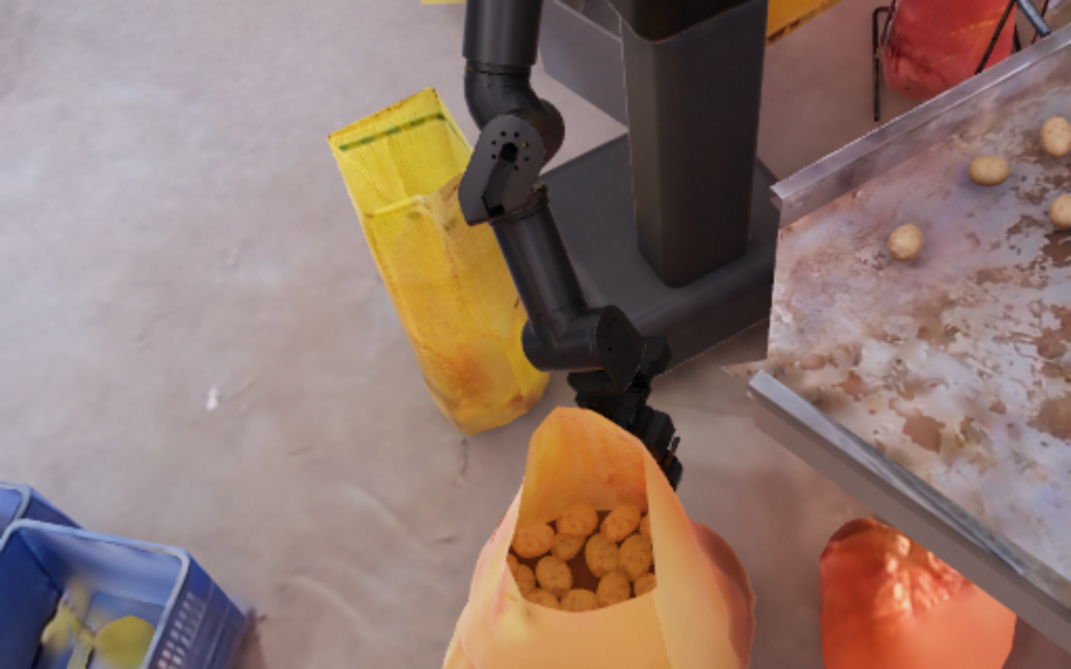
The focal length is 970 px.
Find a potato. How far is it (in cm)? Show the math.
Pixel: (1051, 132)
Opposite edges: (1055, 117), (1055, 158)
Apparent span = 158 - 117 = 41 px
Physical span ≈ 5.2 cm
Depth = focal length * physical span / apparent span = 970 * 5.2 / 41 = 123.0 cm
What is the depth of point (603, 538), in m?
1.479
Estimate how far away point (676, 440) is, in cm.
131.1
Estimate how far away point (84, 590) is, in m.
1.822
